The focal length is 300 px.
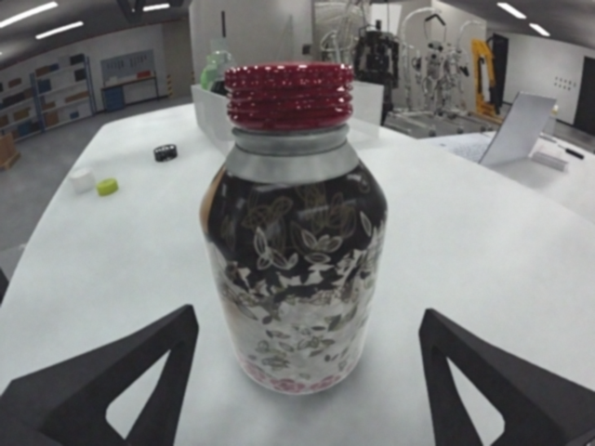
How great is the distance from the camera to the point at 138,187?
34.1 cm

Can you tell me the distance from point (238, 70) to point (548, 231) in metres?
0.321

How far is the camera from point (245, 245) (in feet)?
0.253

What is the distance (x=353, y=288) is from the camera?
0.088 m

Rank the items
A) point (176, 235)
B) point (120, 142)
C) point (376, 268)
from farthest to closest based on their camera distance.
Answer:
point (120, 142), point (176, 235), point (376, 268)

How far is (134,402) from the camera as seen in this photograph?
11.5cm

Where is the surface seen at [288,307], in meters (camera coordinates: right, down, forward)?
(-0.003, 0.025, 0.085)

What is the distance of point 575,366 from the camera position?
0.356ft

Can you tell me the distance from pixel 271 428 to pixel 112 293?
147mm

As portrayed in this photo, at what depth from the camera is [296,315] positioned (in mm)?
87

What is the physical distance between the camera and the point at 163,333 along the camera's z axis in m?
0.083

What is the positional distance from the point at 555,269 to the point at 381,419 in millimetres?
200

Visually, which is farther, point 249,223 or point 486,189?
point 486,189

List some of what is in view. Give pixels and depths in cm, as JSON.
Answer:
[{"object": "laptop", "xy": [514, 136], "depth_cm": 63.0}, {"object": "red capped bottle", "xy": [284, 206], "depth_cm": 7.6}]

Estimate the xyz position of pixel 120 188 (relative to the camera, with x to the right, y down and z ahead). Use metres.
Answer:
(-0.233, -0.046, 0.342)

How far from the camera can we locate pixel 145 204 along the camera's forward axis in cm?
29.7

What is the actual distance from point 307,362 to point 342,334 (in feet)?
0.059

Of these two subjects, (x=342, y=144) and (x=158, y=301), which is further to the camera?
(x=158, y=301)
